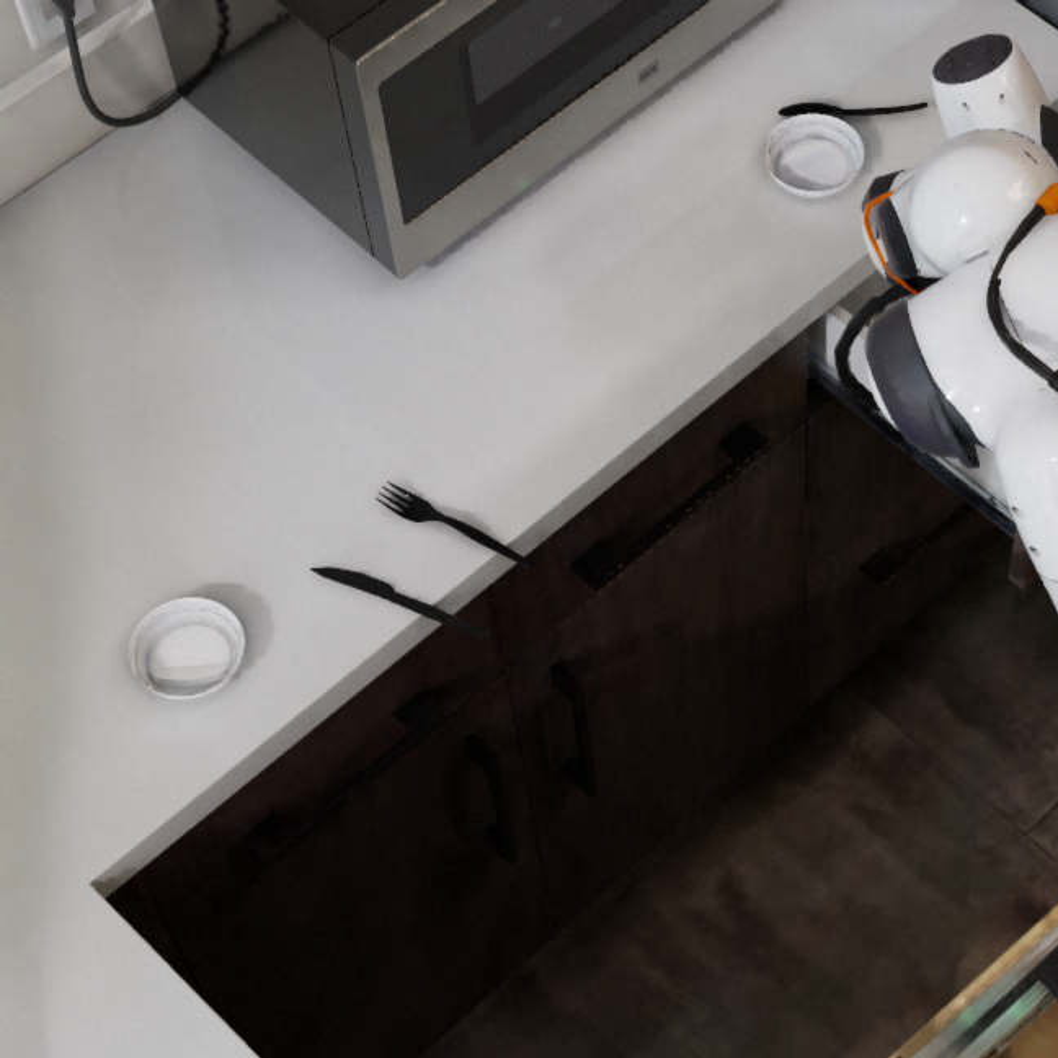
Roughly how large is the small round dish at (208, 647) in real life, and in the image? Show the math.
Actual size ~ 9.1 cm
Opposite edges: (147, 688), (226, 608)
Size in pixels = sqrt((226 - 147)**2 + (688 - 608)**2) = 112 px
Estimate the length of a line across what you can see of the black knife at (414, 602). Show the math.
Actual size ~ 15.2 cm
Opposite edges: (321, 566), (486, 630)
Size in pixels = sqrt((486 - 321)**2 + (630 - 566)**2) = 177 px
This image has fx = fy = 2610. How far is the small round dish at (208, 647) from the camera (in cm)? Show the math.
Distance from the camera = focal length * actual size / size in pixels = 2610 * 9.1 / 112 = 212.1 cm
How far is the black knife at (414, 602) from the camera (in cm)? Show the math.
Distance from the camera = focal length * actual size / size in pixels = 2610 * 15.2 / 177 = 224.1 cm
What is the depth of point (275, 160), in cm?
233.4
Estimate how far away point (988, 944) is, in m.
2.950
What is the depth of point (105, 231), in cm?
235.8
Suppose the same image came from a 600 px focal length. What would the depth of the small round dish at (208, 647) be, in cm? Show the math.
Distance from the camera = focal length * actual size / size in pixels = 600 * 9.1 / 112 = 48.8 cm
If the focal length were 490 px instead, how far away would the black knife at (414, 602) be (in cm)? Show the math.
Distance from the camera = focal length * actual size / size in pixels = 490 * 15.2 / 177 = 42.1 cm
